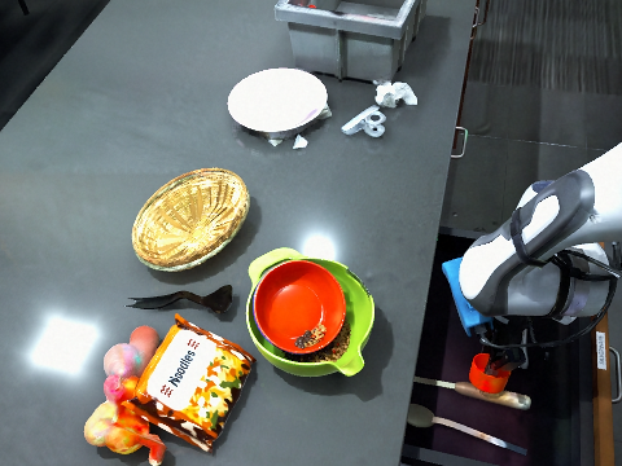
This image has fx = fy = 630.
Q: Which of the surface at x=542, y=140 and the red bowl seen at x=320, y=297 is at the front, depth-wise?
Options: the red bowl seen at x=320, y=297 | the surface at x=542, y=140
A: the red bowl seen at x=320, y=297
Q: In this picture, how far from the camera is the white plate seen at x=299, y=95?
Options: 138 cm | 95 cm
A: 138 cm
Q: Does the camera see the wicker basket seen at x=158, y=251 at a greater distance than the surface at x=232, y=114?
Options: Yes | No
A: No
Q: Could you tell me how far apart the white plate seen at x=299, y=95 and the wicker basket seen at x=158, y=251 really are?
Options: 23 cm | 50 cm
A: 50 cm
Q: What distance is the surface at x=461, y=357 from the camera at?
Options: 481 cm | 52 cm | 109 cm | 229 cm
A: 109 cm
Q: Determine the distance from the surface at x=162, y=240 to the red bowl seen at x=320, y=297.
Options: 19 cm | 11 cm | 31 cm | 52 cm
A: 31 cm
Q: Is the camera more than 200 cm away from the surface at x=162, y=240?
Options: No | Yes
A: No
